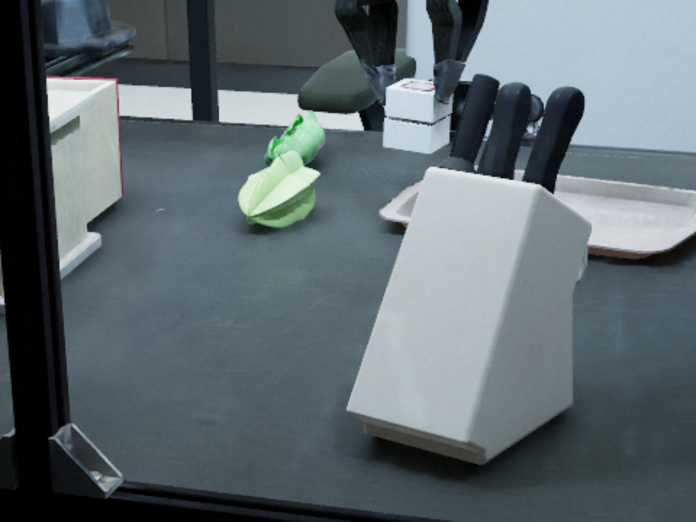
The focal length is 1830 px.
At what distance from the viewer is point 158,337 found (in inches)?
43.65

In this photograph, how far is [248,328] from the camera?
1.120 m

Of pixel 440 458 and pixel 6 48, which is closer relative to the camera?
pixel 6 48

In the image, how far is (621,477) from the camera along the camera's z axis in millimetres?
907

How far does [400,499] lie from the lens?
889 millimetres

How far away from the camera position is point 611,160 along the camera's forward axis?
1.467 metres

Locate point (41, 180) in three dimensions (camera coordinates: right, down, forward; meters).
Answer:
(-0.139, -0.036, 0.832)

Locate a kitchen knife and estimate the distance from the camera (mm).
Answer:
[503,152], 944 mm

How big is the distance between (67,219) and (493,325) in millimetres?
423

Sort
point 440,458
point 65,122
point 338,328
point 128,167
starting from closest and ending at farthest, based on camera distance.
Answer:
point 440,458 → point 338,328 → point 65,122 → point 128,167

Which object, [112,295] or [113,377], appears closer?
[113,377]

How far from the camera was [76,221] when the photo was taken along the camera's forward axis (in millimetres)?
1250

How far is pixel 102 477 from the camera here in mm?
866

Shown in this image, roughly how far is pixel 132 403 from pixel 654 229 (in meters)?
0.441

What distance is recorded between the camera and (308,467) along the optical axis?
3.040ft

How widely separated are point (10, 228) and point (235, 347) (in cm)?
28.3

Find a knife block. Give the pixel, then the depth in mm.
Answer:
[476, 383], 903 mm

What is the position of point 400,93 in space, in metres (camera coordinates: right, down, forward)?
(0.037, -0.117, 1.274)

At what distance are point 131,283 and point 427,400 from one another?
347mm
